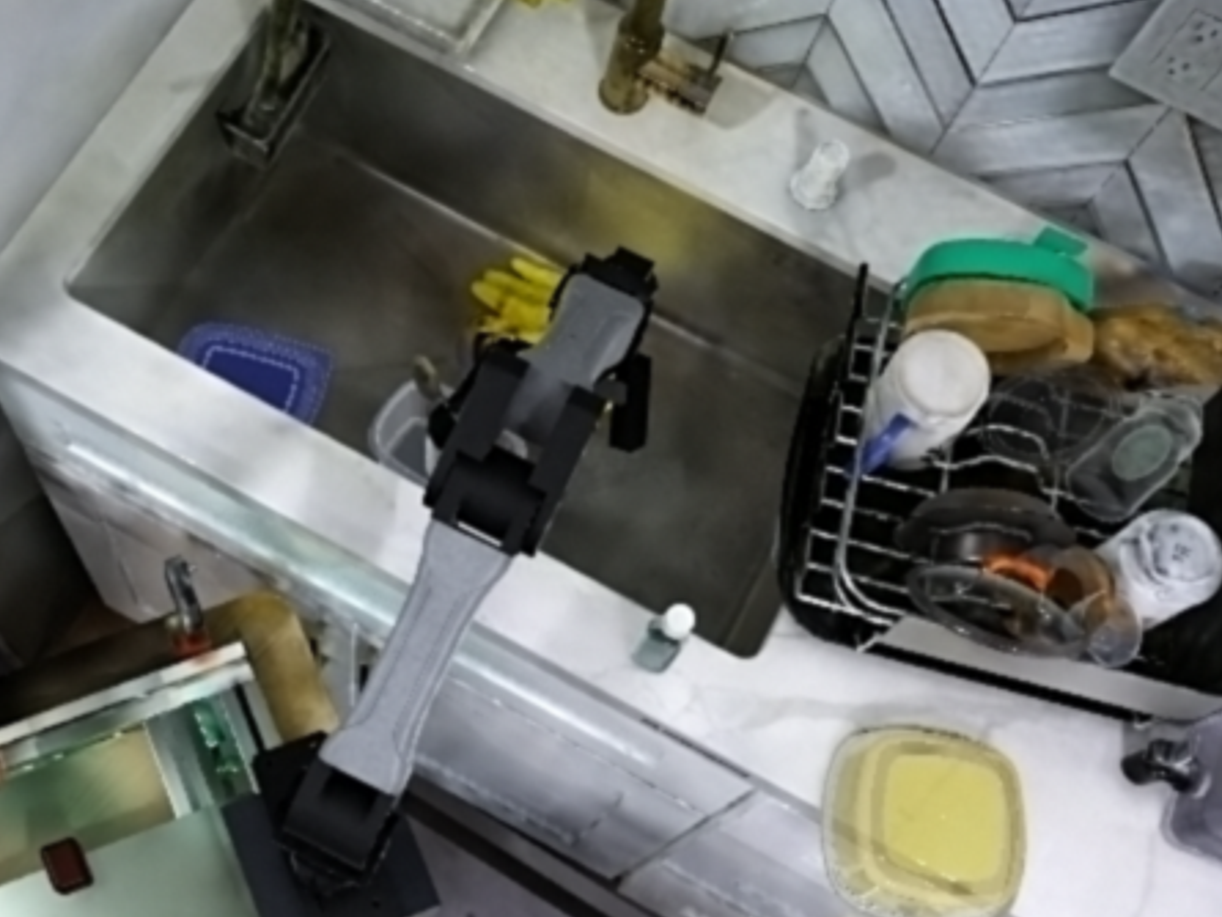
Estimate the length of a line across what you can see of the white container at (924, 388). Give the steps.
Actual size ~ 12.4 cm
Edges: (881, 463), (965, 337)
Apparent size = sqrt((965 - 881)**2 + (463 - 337)**2) = 151 px
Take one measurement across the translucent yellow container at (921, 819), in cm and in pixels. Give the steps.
Actual size ~ 15.8 cm
Edges: (821, 827), (1026, 827)
Apparent size = 1026 - 821 = 205 px
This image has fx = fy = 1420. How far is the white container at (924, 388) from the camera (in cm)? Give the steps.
Distance = focal length * actual size / apparent size = 1420 * 12.4 / 151 = 116.6 cm
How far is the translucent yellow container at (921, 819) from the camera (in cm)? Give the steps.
Distance = focal length * actual size / apparent size = 1420 * 15.8 / 205 = 109.4 cm
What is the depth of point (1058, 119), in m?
1.274
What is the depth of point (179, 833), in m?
1.303
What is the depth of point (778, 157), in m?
1.382
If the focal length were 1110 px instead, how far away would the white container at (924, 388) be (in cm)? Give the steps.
Distance = focal length * actual size / apparent size = 1110 * 12.4 / 151 = 91.2 cm
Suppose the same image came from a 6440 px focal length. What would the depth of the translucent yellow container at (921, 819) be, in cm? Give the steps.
Distance = focal length * actual size / apparent size = 6440 * 15.8 / 205 = 496.4 cm
